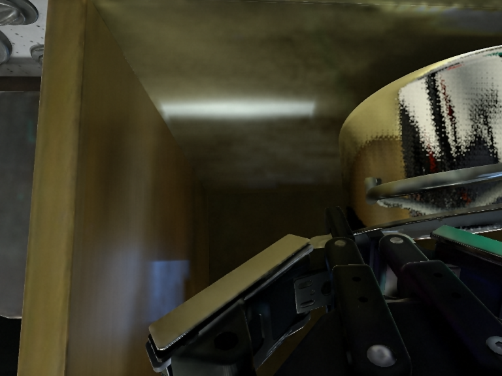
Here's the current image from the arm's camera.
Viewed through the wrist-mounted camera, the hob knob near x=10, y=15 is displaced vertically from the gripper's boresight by 129mm up.
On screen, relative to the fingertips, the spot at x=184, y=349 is lower.
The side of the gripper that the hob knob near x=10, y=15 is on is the left.
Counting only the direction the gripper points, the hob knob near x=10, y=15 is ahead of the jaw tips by 240mm.
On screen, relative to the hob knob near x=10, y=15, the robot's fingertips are lower.
